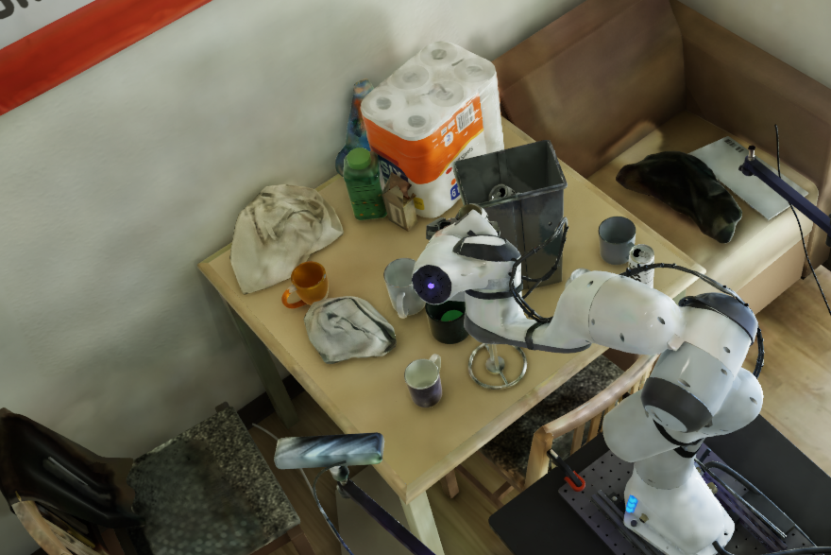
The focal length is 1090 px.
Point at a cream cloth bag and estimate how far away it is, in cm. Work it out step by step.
Position in the image: (273, 251)
Edges: (233, 267), (321, 196)
Size in pixels = √((321 - 233)² + (267 - 196)²) = 113 px
Real size ≈ 29.0 cm
Depth = focal length × real size / size in pixels = 1090 × 29.0 / 113 = 279.7 cm
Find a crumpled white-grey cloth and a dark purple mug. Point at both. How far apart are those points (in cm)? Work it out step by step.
Crumpled white-grey cloth: at (369, 333), depth ≈ 251.2 cm
Dark purple mug: at (426, 391), depth ≈ 236.4 cm
Difference across the image ≈ 17.8 cm
Depth difference = 251.2 - 236.4 = 14.8 cm
Distance = √(difference across the image² + depth difference²) = √(17.8² + 14.8²) = 23.1 cm
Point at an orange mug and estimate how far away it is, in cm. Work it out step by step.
Position in the image: (315, 285)
Edges: (299, 264), (307, 304)
Size in pixels = √((307 - 299)² + (304 - 264)²) = 41 px
Real size ≈ 9.8 cm
Depth = focal length × real size / size in pixels = 1090 × 9.8 / 41 = 260.5 cm
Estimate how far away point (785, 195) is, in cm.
212.7
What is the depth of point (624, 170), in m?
3.13
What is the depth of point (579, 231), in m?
2.69
